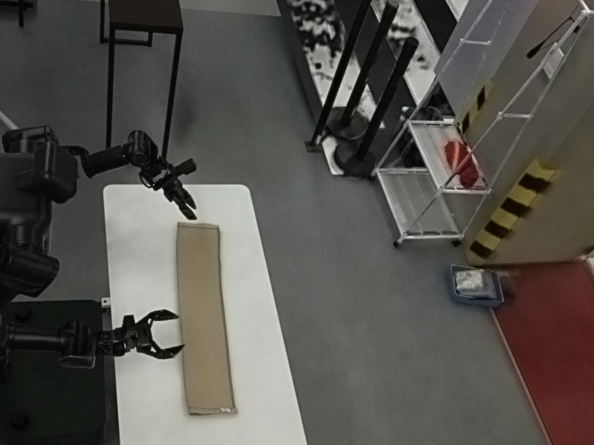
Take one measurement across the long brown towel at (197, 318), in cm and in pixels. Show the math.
True span ≈ 16.5 cm
Endpoints: (179, 320), (224, 316)
Span in pixels = √((224 − 179)² + (320 − 316)²) = 45 px
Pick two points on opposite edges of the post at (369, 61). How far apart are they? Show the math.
True span ≈ 90.9 cm
Endpoints: (341, 139), (392, 0)
Span in pixels = √((392 − 341)² + (139 − 0)²) = 148 px
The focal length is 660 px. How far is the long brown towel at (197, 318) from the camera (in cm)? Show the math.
Distance from the camera = focal length × true span ÷ span in pixels = 660 × 16.5 ÷ 45 = 242.0 cm
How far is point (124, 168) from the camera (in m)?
3.764
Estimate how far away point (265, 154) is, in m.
4.069
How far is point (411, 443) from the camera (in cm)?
312.9
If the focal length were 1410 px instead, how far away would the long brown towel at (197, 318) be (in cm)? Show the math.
Distance from the camera = focal length × true span ÷ span in pixels = 1410 × 16.5 ÷ 45 = 517.0 cm
